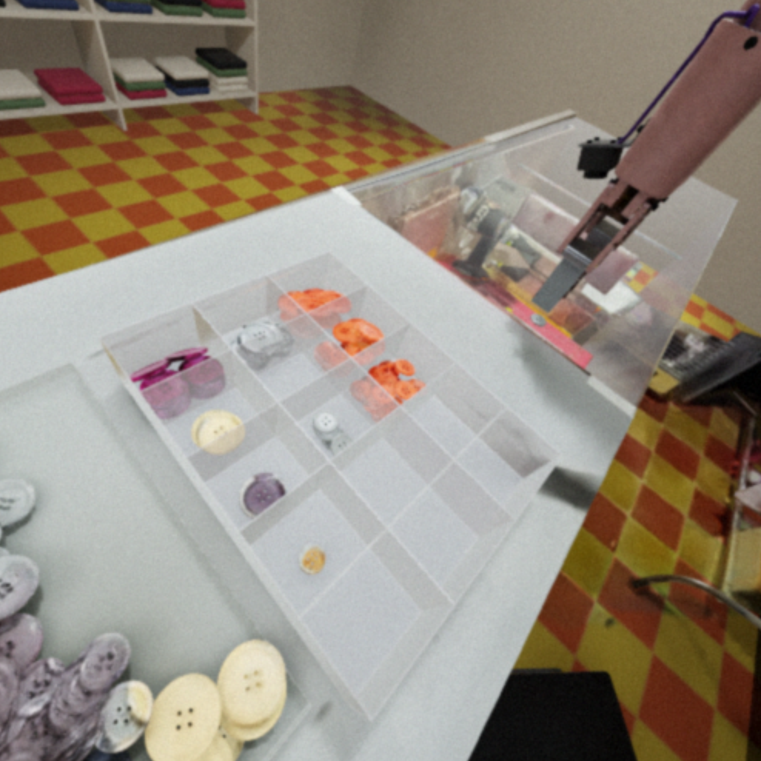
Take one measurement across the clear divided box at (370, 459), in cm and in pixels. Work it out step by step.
True size ~ 24.7 cm
Endpoints: (246, 281), (464, 592)
Apparent size = sqrt((464 - 246)**2 + (592 - 281)**2) = 380 px
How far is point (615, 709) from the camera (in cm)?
79.7
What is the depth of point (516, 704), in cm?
76.4
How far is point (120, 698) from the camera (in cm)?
15.2
